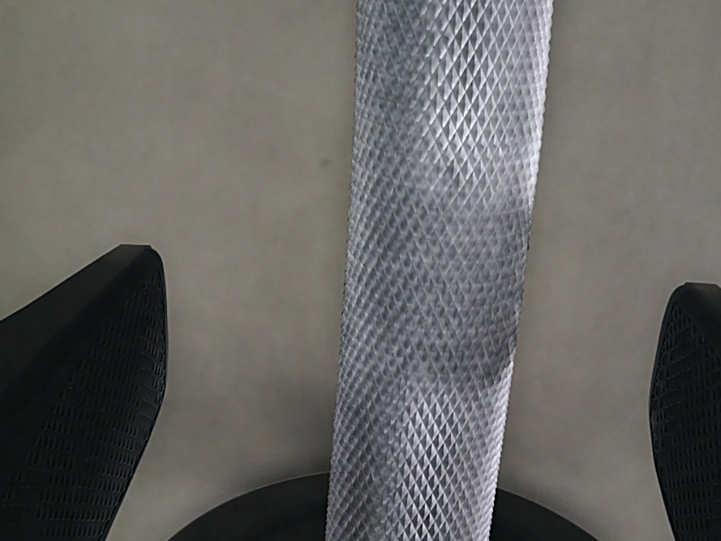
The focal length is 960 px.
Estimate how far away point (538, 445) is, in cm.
19.7
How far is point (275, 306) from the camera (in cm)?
19.0
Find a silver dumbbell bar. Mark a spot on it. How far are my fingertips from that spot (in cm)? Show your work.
Where the fingertips would meet: at (413, 327), depth ≈ 12.7 cm
Silver dumbbell bar: at (474, 86), depth ≈ 11.6 cm
Forward = object depth - fingertip depth = 11.6 - 12.7 = -1.1 cm
Right of the fingertips ≈ 0.7 cm
Down from the fingertips ≈ -3.0 cm
Distance = √(forward² + right² + down²) = √((-1.1)² + 0.7² + (-3.0)²) = 3.3 cm
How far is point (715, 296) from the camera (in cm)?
11.7
